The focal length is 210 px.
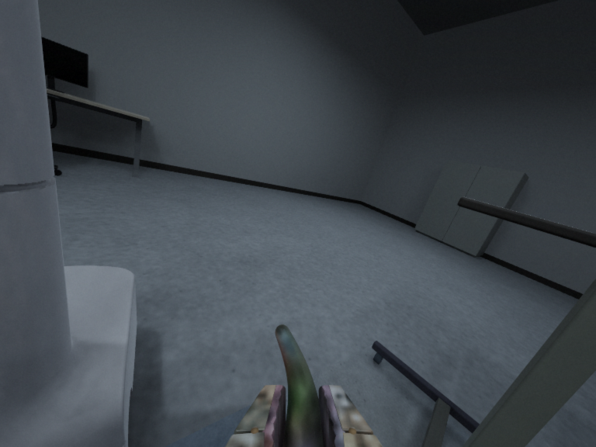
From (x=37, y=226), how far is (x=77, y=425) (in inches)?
14.16

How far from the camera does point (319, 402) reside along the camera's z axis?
0.122 meters

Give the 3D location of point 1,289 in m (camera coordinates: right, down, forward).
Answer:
(-0.366, 0.082, 0.265)

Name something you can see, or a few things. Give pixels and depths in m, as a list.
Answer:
- green long vegetable [303, 410]: 0.115 m

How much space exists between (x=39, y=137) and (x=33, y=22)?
0.120m

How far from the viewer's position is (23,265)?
27.6 centimetres

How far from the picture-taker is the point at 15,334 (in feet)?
0.957

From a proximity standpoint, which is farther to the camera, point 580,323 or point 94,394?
point 94,394

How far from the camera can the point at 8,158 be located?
0.776ft

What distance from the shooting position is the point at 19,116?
0.773ft

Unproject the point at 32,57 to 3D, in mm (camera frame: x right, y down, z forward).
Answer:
(-294, -184, 238)

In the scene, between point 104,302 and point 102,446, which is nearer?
point 102,446

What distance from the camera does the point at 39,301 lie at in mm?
308

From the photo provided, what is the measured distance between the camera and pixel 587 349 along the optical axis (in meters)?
0.304

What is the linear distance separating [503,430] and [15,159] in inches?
31.55

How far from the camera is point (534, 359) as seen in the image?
0.352 metres

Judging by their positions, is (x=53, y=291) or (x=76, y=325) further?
(x=76, y=325)

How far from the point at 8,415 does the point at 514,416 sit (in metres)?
0.787
